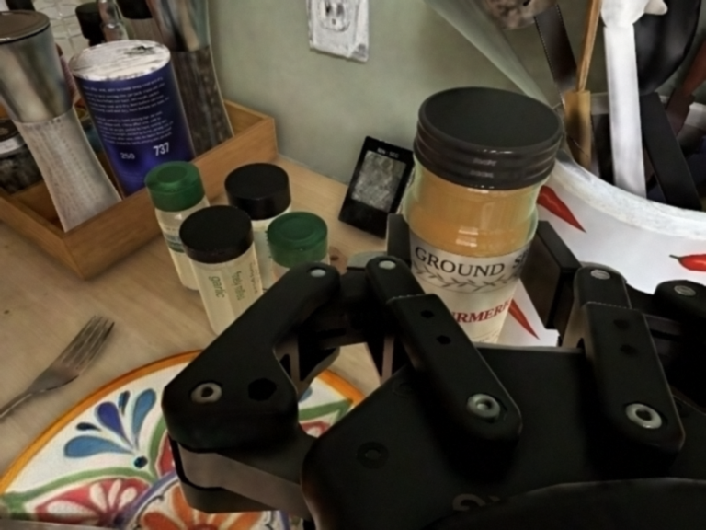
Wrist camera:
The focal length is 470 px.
lateral correction for the tall salt grinder at 59,161	Left 29.9 cm
the tall salt grinder at 59,161 depth estimate	39.6 cm
TCP to the dark blue canister along tool axis	26.4 cm
